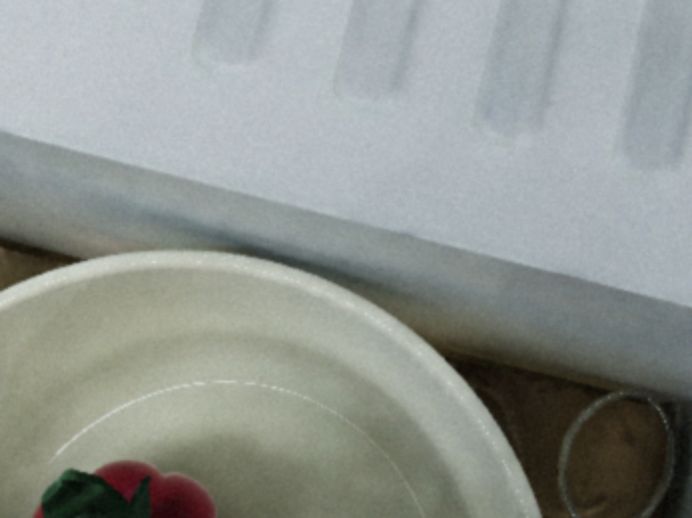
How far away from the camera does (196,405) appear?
7.24 inches

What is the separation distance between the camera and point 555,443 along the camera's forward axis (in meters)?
0.186

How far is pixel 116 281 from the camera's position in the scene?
139mm

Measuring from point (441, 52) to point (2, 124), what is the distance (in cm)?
5.5

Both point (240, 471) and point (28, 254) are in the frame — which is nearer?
point (240, 471)

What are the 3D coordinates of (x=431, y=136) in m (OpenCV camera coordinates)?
(0.011, -0.015, 0.103)

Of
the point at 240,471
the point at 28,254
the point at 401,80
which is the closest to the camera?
the point at 401,80

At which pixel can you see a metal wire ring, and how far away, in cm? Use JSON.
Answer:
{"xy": [563, 465], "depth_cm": 18.2}

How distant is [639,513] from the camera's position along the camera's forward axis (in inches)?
7.12

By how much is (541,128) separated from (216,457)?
11.3cm

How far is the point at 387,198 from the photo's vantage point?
10.1cm

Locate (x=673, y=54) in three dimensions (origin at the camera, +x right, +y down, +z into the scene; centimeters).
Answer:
(4.3, -2.6, 10.7)

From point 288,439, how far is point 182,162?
9.6cm

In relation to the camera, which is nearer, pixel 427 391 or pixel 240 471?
pixel 427 391

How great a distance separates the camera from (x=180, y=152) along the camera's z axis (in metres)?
0.101

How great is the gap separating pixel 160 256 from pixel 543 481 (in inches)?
4.15

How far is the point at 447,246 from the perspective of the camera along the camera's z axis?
0.331 ft

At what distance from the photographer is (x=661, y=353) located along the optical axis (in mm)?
143
